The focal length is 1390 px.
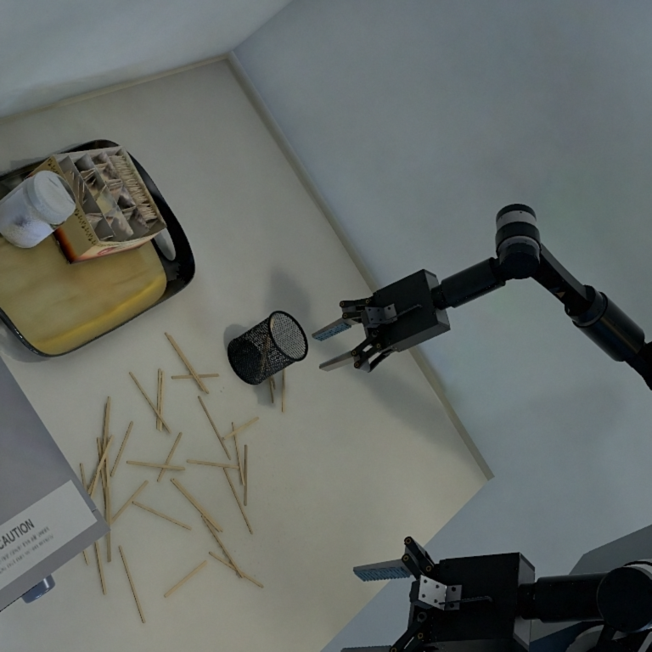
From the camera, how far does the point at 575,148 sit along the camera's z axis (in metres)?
2.42

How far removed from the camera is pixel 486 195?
2521 millimetres

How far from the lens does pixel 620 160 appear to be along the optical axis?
2.39 metres

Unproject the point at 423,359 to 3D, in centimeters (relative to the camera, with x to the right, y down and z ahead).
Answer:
(18.7, 6.4, 267.9)

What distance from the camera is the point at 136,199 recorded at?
7.028ft

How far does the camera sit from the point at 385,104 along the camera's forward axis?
100.84 inches

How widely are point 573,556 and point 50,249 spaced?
119.9 cm

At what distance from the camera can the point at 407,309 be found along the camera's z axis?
81.67 inches

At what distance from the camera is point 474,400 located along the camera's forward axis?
2.65m

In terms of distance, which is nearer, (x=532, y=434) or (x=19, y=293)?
(x=19, y=293)

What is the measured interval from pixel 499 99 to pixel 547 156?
13.1cm

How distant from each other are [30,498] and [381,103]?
133.8 centimetres

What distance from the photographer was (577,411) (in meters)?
2.56

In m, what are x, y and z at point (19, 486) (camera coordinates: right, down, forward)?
(-0.313, 0.164, 1.428)

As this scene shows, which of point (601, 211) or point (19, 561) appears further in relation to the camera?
point (601, 211)

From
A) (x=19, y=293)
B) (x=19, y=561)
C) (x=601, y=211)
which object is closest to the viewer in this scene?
(x=19, y=561)

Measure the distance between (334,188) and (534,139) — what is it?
41.4cm
